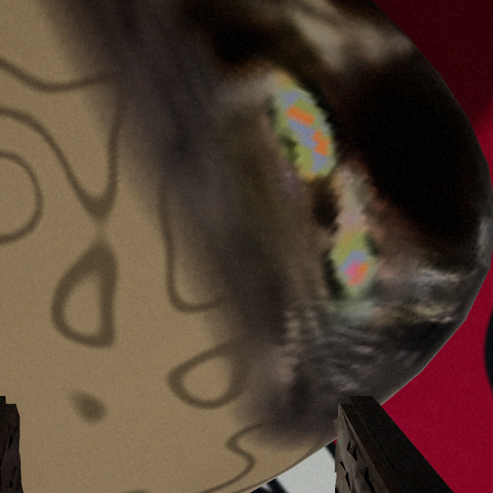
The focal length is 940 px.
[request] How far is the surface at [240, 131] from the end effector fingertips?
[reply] approximately 8.2 centimeters
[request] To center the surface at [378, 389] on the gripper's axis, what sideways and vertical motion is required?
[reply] right 5.9 centimeters and down 2.1 centimeters
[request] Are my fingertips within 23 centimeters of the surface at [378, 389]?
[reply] yep
